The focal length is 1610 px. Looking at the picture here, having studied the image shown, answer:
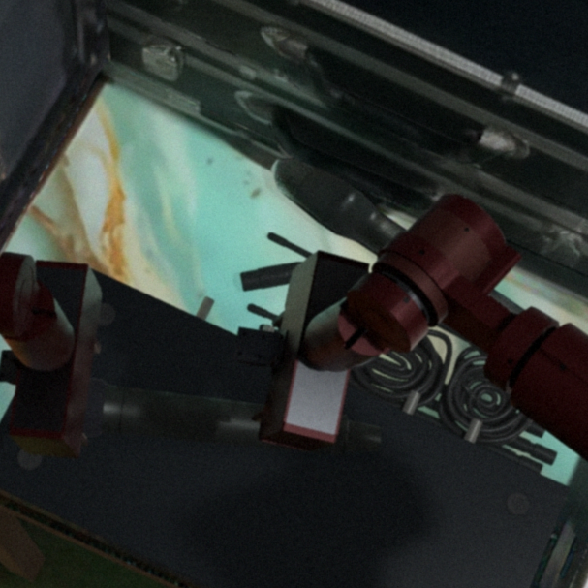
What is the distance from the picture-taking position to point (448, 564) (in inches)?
57.05

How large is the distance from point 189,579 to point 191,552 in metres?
0.028

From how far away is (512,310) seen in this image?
1539 mm

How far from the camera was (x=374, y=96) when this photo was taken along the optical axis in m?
1.408

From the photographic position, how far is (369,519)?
1457 mm

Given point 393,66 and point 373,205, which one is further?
point 373,205

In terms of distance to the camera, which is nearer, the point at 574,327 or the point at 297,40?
the point at 574,327

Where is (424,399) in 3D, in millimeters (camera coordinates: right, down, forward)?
(123, 99, 1511)

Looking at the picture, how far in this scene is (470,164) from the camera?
4.754 ft

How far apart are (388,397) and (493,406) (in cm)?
10.2

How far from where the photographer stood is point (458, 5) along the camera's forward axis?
1.322 meters

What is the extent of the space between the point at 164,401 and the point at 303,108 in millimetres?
301

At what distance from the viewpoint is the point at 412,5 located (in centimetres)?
132.0

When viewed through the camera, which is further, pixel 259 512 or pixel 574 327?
pixel 259 512

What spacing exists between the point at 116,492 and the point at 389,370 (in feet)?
0.931

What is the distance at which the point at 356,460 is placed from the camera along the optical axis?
1.472 m

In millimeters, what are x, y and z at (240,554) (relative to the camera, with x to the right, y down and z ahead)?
(-48, 234, 1441)
